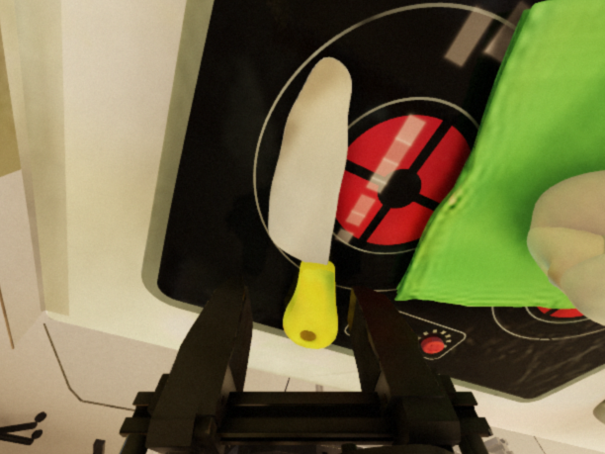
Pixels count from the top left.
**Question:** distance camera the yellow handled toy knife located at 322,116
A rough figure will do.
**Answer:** Approximately 8 cm.

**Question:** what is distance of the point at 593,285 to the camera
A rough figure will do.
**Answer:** Approximately 6 cm.

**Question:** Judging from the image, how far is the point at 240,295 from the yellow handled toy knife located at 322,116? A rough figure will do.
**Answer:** Approximately 7 cm.

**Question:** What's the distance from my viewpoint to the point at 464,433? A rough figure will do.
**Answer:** Approximately 7 cm.

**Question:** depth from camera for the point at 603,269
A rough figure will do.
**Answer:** Approximately 6 cm.

